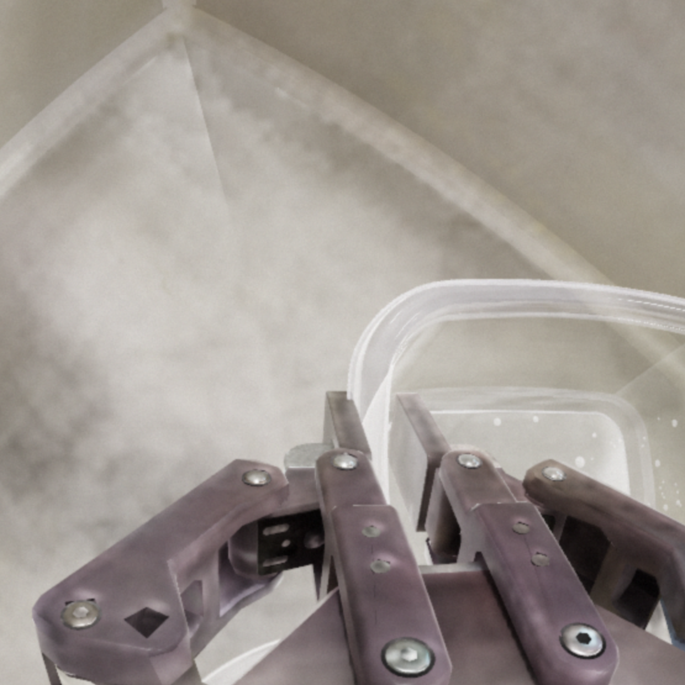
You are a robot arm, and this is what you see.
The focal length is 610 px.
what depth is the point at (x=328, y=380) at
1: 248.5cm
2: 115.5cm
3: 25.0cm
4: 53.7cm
3: 25.0cm
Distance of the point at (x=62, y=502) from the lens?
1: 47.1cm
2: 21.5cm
2: 21.5cm
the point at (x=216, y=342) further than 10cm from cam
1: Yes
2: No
1: Yes
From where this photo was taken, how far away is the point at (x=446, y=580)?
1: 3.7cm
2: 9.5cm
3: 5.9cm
2: 9.5cm
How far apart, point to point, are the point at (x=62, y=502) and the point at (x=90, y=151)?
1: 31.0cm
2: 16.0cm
2: 16.0cm
